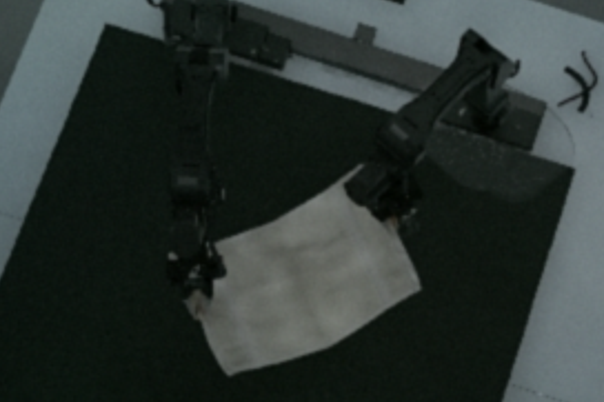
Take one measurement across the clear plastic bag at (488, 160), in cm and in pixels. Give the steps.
True size ≈ 27.0 cm
Edges: (440, 168), (574, 148)
Size in pixels = √((574 - 440)² + (168 - 148)²) = 135 px
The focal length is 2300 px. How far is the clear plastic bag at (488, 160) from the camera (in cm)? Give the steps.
Depth = focal length × true size / size in pixels = 2300 × 27.0 / 135 = 460.0 cm
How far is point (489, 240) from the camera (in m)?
4.48
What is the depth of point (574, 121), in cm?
458.9
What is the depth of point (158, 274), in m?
4.43
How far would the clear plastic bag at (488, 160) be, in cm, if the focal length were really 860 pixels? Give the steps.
Depth = focal length × true size / size in pixels = 860 × 27.0 / 135 = 172.0 cm
